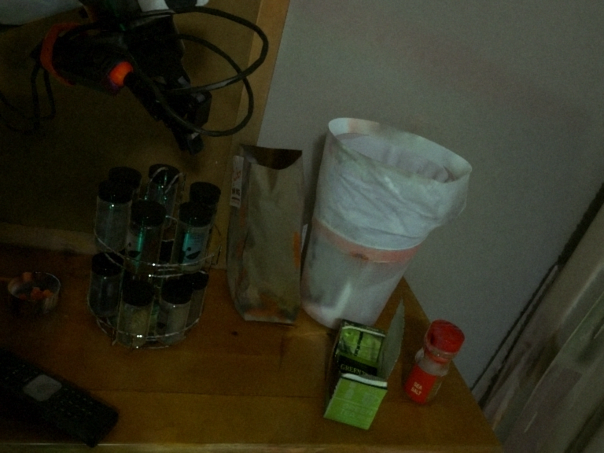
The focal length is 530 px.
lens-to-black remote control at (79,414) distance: 63.4 cm.
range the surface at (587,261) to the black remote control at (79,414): 109.5 cm.
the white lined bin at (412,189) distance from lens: 76.5 cm.
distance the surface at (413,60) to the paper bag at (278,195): 43.1 cm.
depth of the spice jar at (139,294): 73.0 cm.
